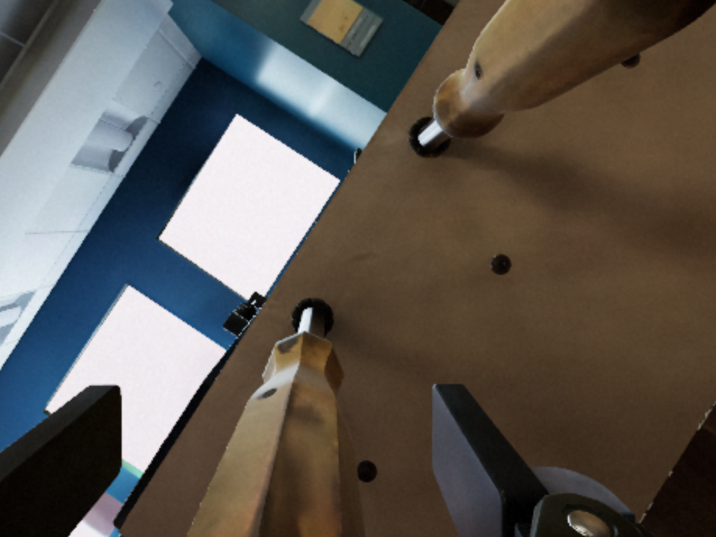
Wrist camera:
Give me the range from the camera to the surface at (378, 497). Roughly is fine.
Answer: 0.29 m
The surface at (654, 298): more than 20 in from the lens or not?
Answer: nope
